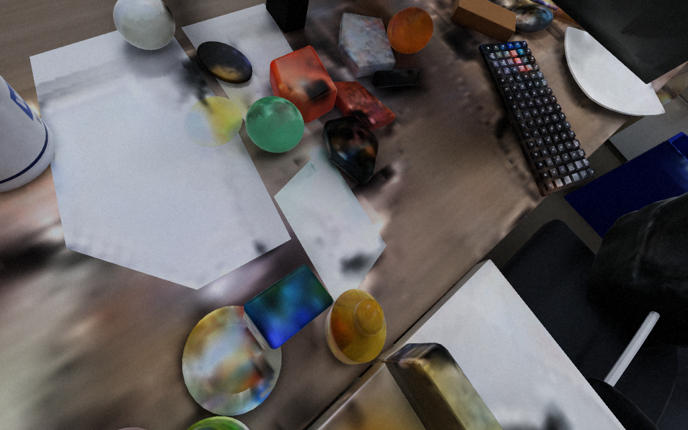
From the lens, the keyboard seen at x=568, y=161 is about 58.1 centimeters away.
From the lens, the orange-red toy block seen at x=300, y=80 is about 46.5 centimeters away.
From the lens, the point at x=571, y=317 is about 76.0 centimeters away.
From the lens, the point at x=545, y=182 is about 54.9 centimeters away.
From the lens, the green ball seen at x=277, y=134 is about 40.8 centimeters away.
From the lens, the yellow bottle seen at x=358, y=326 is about 31.0 centimeters away.
